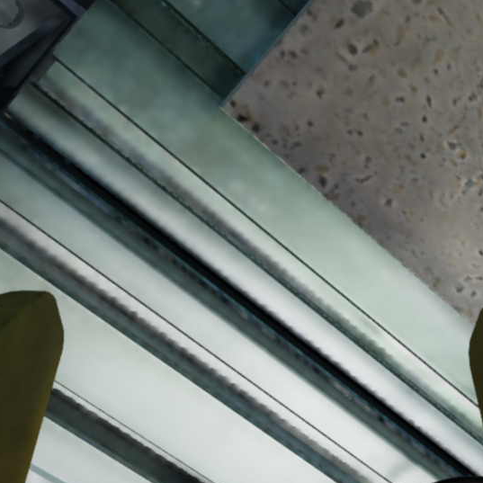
Does the ray from the fingers go within 1.1 inches of the surface at column 252, row 332? Answer in JSON.
Answer: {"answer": false}
Along the gripper's forward direction, how far do the fingertips have left to the surface at column 235, row 101? (in inches) Answer in JSON.
Answer: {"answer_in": 2.1}
Give the horizontal offset in the image from the fingertips to the surface at column 235, row 101. (in inches) Answer in JSON. Positive means right.
Answer: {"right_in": -0.3}
